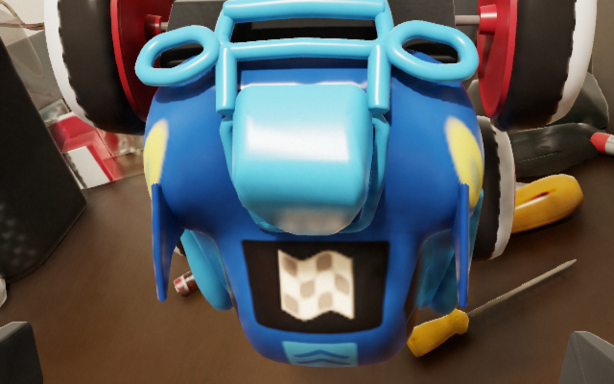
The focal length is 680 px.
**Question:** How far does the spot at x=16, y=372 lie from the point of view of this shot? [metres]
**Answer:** 0.107 metres

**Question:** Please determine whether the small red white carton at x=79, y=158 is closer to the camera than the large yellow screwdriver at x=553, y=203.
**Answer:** No

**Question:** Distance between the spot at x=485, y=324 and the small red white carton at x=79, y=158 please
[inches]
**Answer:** 20.3 inches

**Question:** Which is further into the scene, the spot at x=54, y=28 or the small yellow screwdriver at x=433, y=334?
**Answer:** The small yellow screwdriver at x=433, y=334

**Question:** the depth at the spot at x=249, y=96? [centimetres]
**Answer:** 12.1 centimetres

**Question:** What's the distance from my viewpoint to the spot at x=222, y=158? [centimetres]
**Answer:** 13.2 centimetres

